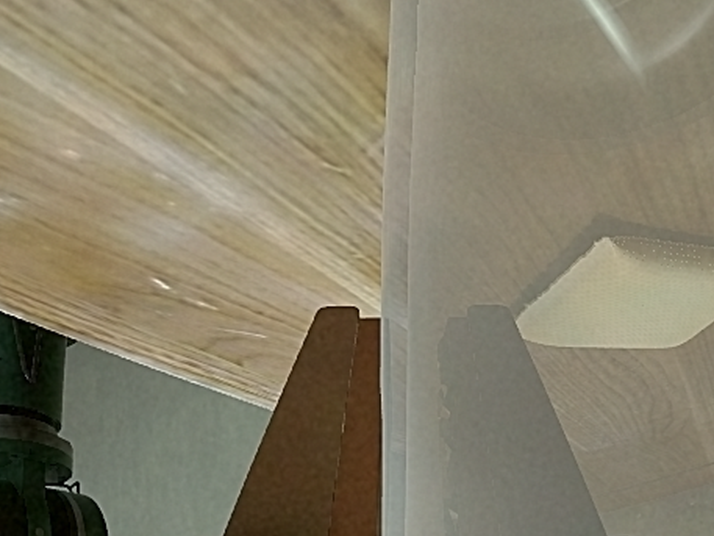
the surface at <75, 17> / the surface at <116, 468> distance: 1794 mm
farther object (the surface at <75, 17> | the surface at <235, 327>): the surface at <235, 327>
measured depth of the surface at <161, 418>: 1666 mm
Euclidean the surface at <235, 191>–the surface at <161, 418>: 1604 mm
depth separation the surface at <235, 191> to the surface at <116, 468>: 1506 mm
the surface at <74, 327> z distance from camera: 253 mm
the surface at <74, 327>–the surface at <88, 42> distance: 146 mm
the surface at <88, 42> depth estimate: 141 mm
